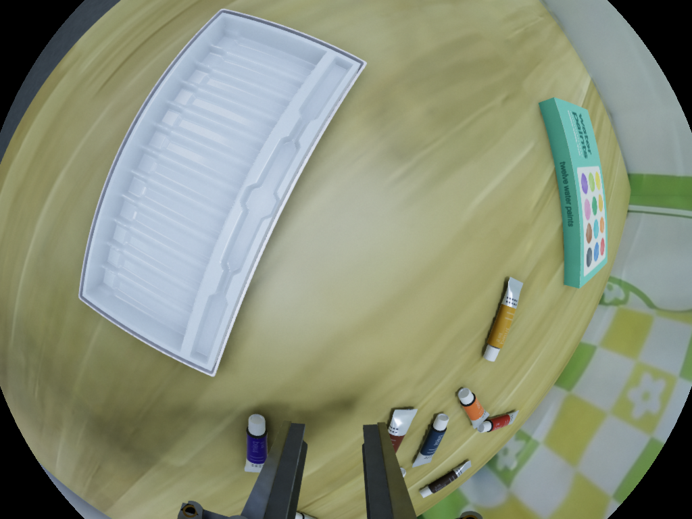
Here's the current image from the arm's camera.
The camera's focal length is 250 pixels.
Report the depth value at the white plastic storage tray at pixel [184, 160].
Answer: 104 millimetres
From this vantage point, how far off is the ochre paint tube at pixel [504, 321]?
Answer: 157 millimetres
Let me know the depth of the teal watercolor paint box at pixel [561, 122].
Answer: 142 millimetres
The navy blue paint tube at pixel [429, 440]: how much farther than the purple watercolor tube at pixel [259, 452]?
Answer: 36 millimetres
